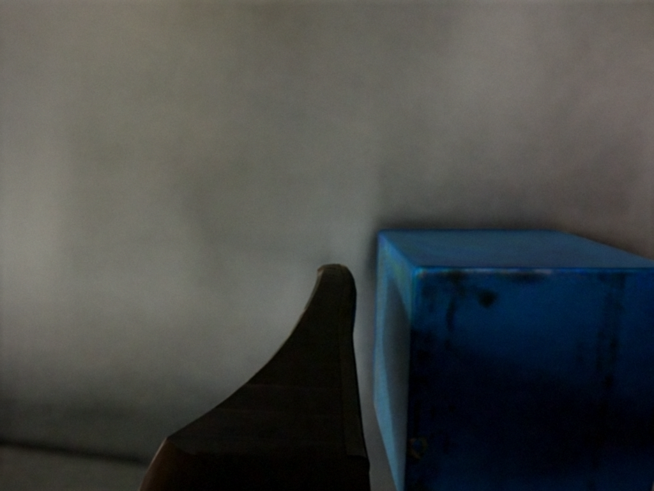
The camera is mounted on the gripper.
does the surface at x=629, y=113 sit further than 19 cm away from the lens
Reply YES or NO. NO
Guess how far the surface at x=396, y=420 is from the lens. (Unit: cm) 11.6
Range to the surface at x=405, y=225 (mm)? 148
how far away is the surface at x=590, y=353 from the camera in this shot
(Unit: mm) 102
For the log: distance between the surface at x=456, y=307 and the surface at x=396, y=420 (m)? 0.032
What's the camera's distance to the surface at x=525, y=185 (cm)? 14.8
